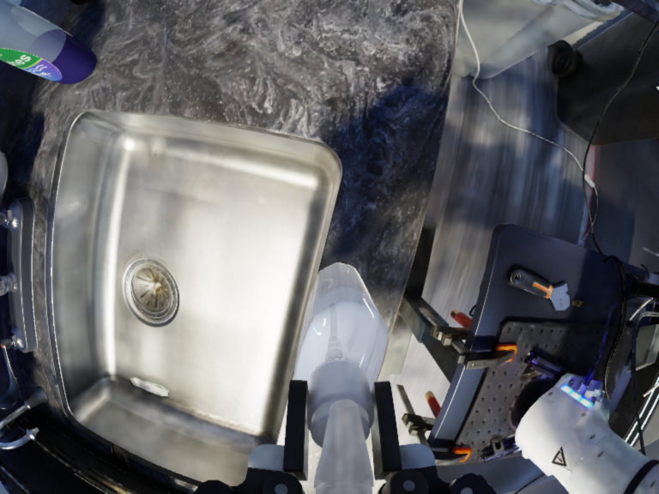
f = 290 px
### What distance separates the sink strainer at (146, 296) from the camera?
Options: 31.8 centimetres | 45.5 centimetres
45.5 centimetres

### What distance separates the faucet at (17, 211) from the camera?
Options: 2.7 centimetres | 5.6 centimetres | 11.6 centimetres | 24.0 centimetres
24.0 centimetres

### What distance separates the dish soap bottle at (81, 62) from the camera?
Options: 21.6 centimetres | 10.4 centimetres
21.6 centimetres

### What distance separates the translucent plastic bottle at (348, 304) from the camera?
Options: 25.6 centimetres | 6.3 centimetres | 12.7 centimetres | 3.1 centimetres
12.7 centimetres

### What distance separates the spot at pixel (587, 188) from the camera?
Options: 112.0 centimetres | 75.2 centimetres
112.0 centimetres

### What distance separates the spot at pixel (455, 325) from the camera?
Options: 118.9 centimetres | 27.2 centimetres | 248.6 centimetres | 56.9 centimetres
118.9 centimetres

